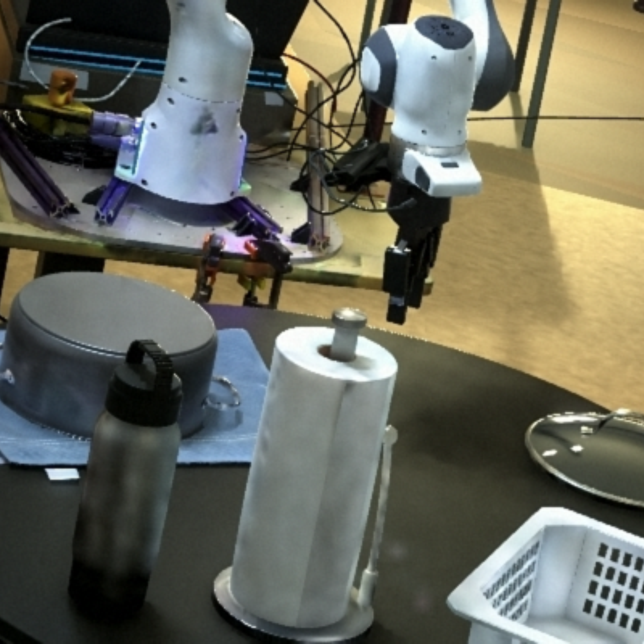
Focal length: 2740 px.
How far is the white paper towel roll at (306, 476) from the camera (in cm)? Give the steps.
Actual size ≈ 12.5 cm
Endpoints: (251, 465), (373, 490)
Size in pixels = √((373 − 251)² + (490 − 465)²) = 125 px
Depth = focal length × actual size ÷ size in pixels = 2740 × 12.5 ÷ 125 = 274.0 cm
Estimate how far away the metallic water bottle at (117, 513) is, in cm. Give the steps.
Actual size ≈ 8.6 cm
Endpoints: (78, 506), (164, 523)
Size in pixels = √((164 − 78)² + (523 − 506)²) = 88 px
Depth = focal length × actual size ÷ size in pixels = 2740 × 8.6 ÷ 88 = 267.8 cm
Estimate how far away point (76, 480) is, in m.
2.989
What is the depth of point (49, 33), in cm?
392.1
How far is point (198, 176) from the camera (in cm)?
365.4
